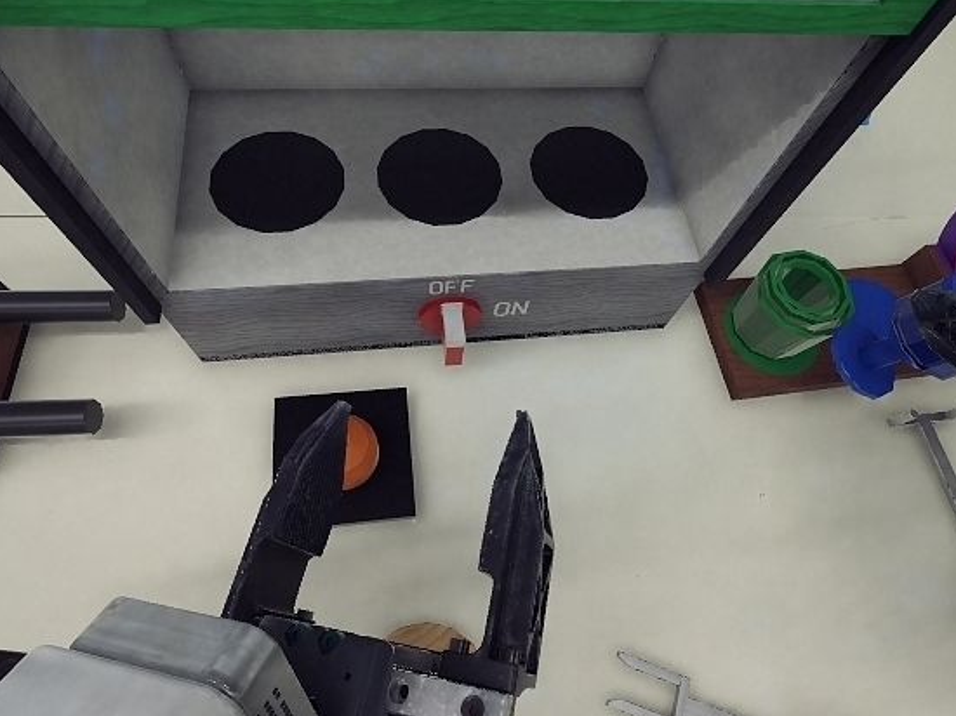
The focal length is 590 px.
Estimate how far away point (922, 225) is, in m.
0.47
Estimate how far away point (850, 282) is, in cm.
41.9
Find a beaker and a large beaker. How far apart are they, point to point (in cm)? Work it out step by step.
Beaker: pixel (800, 320), depth: about 34.3 cm
Large beaker: pixel (777, 343), depth: about 36.2 cm
Difference in the image plane: about 1.3 cm
Depth difference = 36.2 - 34.3 = 1.9 cm
Straight-line distance = sqrt(difference in the image plane^2 + depth difference^2) = sqrt(1.3^2 + 1.9^2) = 2.3 cm
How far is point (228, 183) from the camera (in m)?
0.31
